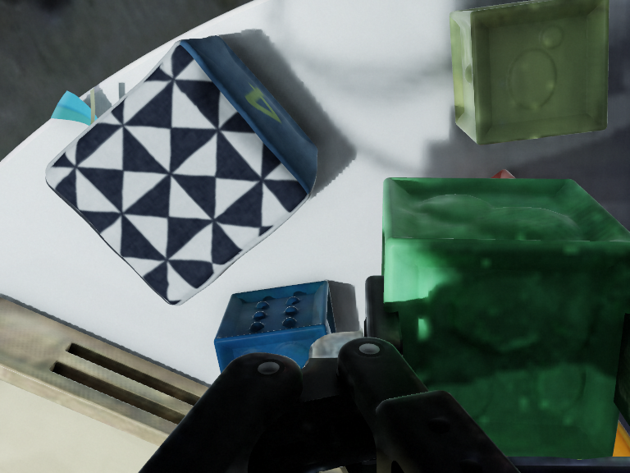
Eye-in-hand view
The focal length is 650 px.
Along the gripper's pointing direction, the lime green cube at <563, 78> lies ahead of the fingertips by 120 mm.
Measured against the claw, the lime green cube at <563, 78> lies right.
